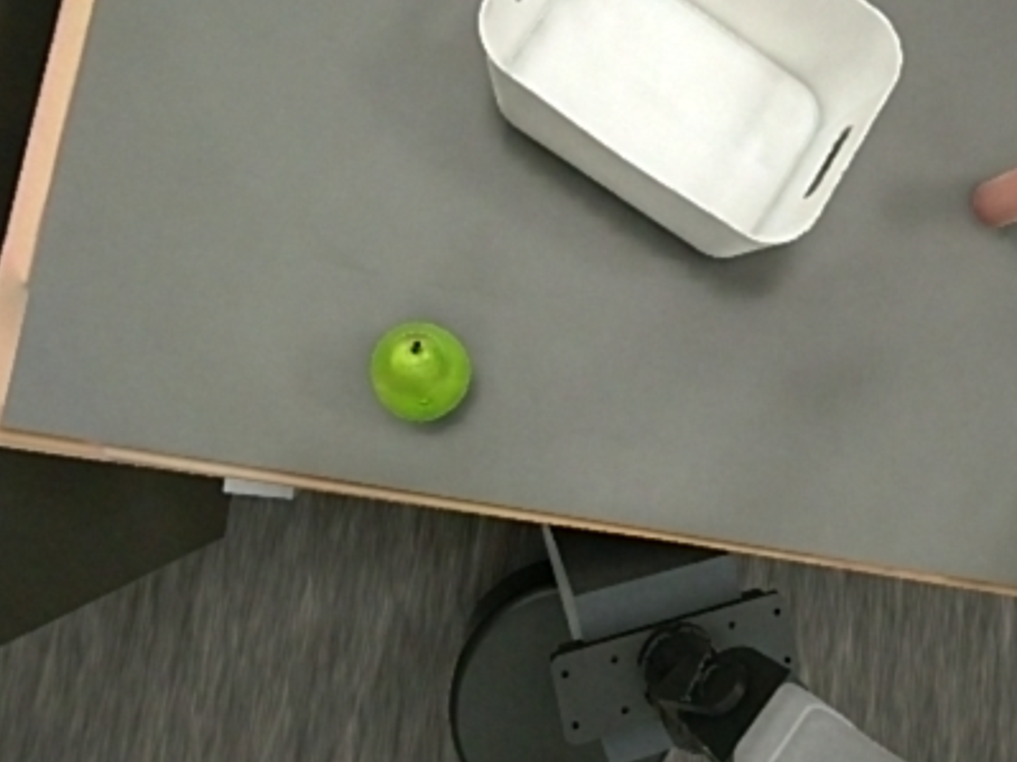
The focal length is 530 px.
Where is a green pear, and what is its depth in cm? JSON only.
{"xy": [411, 378], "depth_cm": 34.8}
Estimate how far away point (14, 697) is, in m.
1.05
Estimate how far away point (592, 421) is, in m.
0.44
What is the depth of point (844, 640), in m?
1.28
